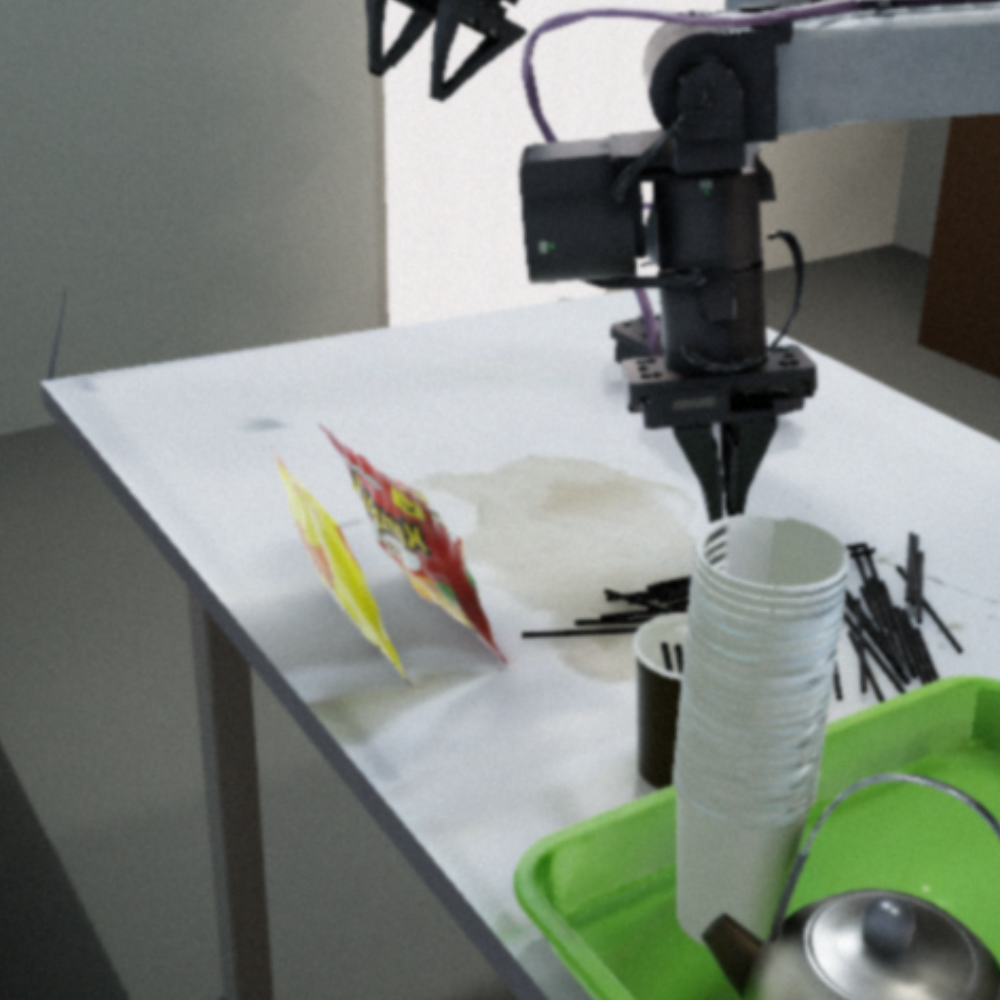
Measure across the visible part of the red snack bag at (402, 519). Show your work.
Actual size ≈ 17.4 cm
Edge pixels: (330, 431), (492, 631)
Size in the image = √((492 - 330)² + (631 - 431)²) = 257 px
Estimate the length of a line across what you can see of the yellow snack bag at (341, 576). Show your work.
Actual size ≈ 15.0 cm
Edge pixels: (280, 458), (384, 657)
Size in the image = √((384 - 280)² + (657 - 458)²) = 225 px
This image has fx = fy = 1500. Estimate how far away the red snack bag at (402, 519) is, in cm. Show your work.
Distance = focal length · actual size / size in the image = 1500 · 17.4 / 257 = 101.6 cm
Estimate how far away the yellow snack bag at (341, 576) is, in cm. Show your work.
Distance = focal length · actual size / size in the image = 1500 · 15.0 / 225 = 100.0 cm
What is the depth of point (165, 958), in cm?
175.5
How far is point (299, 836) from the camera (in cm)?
195.6
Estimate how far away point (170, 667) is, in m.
2.292
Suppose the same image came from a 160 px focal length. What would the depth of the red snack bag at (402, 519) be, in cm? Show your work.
Distance = focal length · actual size / size in the image = 160 · 17.4 / 257 = 10.8 cm
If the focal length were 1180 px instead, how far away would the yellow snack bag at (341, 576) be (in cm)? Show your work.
Distance = focal length · actual size / size in the image = 1180 · 15.0 / 225 = 78.7 cm
